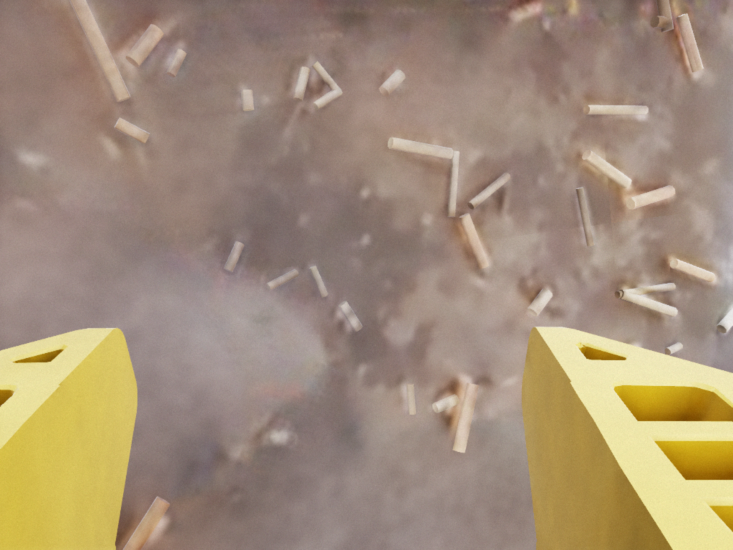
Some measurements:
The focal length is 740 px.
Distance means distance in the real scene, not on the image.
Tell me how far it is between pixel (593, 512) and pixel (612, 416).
My estimate is 9 mm.
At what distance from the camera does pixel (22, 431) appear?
Depth: 70 mm.
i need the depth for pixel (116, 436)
I'd say 98 mm.
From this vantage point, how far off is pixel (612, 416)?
It's roughly 71 mm from the lens.
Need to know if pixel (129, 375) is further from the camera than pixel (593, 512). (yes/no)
Yes
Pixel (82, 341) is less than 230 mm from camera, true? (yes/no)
Yes
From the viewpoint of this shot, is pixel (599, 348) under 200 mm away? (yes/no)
Yes
